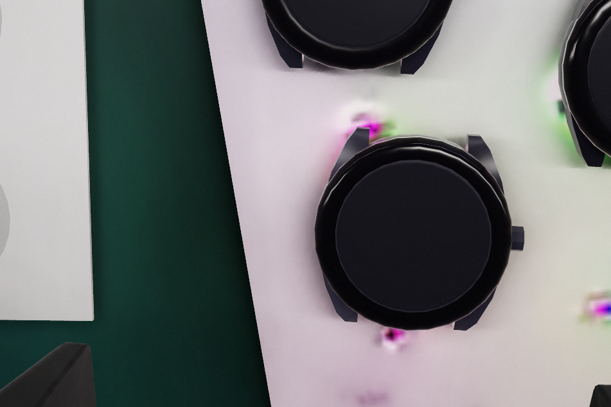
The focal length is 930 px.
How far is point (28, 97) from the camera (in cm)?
21.2
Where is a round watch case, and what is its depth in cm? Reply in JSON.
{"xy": [410, 257], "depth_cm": 18.7}
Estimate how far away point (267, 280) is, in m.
0.202
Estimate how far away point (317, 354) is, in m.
0.203
